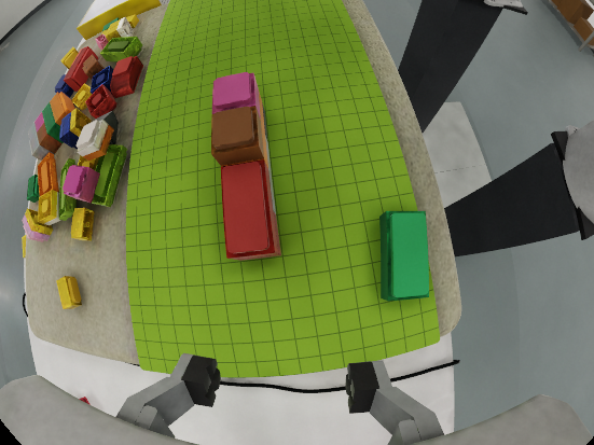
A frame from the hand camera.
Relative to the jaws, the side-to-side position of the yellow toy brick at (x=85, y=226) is 0.21 m to the left.
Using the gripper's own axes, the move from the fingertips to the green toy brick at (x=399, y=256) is 0.07 m to the right, 0.02 m up and 0.08 m forward.
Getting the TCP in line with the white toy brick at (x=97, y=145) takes 0.19 m to the left and 0.10 m up.
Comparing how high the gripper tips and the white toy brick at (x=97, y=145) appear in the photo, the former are lower.
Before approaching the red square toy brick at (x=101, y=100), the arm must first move 0.23 m to the left and 0.15 m up.
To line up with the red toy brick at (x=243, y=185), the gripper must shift left.
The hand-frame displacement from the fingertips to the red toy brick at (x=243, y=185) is 0.03 m to the left, 0.07 m up and 0.09 m forward.
